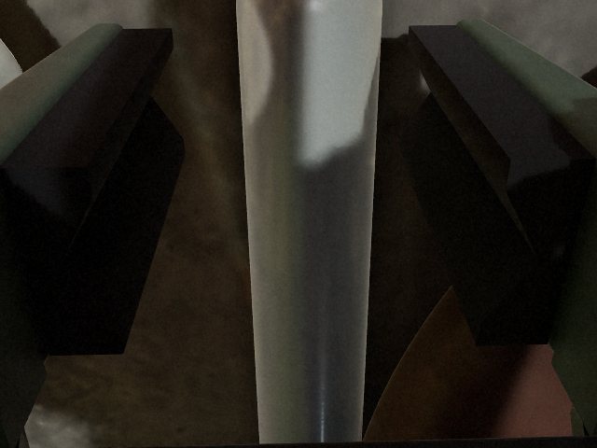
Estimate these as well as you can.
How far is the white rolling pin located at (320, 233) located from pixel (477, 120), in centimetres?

6.0

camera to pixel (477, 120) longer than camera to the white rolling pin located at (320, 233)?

Nope

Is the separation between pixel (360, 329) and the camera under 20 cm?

Yep

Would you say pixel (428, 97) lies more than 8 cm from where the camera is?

Yep

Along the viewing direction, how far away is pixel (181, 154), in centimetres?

10.2

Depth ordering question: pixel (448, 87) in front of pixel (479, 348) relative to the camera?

Yep

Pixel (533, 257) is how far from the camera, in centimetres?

6.0

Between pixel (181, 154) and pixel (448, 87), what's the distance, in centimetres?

4.7

